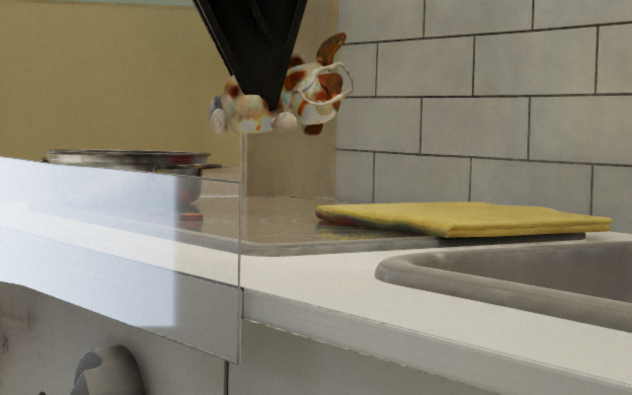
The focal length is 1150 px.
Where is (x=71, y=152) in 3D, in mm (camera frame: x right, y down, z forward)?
(-138, -25, 645)

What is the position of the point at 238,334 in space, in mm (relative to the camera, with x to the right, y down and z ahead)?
(-25, 44, 368)

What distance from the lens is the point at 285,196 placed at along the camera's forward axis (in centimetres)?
78.3

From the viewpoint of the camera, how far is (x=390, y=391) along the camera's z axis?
1.048 feet

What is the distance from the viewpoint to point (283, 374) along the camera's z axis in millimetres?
366

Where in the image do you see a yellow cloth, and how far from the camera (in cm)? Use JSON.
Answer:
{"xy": [526, 220], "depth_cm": 52.7}

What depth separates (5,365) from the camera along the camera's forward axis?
595 mm

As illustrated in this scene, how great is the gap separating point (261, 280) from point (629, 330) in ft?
0.433

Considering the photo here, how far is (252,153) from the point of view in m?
0.780

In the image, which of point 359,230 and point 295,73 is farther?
point 295,73

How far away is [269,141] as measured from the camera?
0.786 meters

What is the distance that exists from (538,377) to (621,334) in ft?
0.154

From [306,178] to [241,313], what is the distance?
1.435 ft

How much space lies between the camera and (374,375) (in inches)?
12.82

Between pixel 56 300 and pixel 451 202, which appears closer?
pixel 56 300

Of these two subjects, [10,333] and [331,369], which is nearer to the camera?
[331,369]

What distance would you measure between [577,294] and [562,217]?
229 mm

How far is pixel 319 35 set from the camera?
80.2 cm
